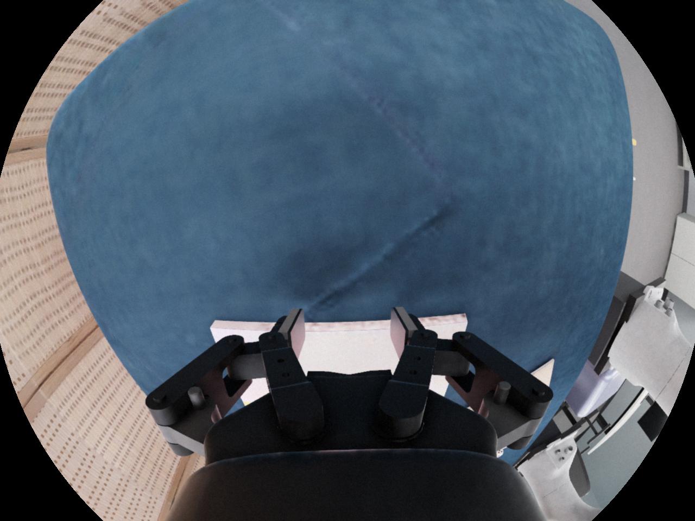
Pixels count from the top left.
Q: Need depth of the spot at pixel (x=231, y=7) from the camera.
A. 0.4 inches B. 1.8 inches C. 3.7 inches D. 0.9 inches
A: C
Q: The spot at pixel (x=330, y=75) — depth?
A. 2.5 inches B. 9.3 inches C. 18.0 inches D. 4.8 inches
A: D
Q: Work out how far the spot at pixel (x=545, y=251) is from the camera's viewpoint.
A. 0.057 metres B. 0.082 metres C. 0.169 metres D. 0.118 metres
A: C
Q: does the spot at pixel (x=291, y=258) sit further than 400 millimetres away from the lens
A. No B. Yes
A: A
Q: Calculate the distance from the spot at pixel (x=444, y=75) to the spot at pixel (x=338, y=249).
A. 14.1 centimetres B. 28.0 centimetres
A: A
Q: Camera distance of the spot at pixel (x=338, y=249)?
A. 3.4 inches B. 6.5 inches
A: B
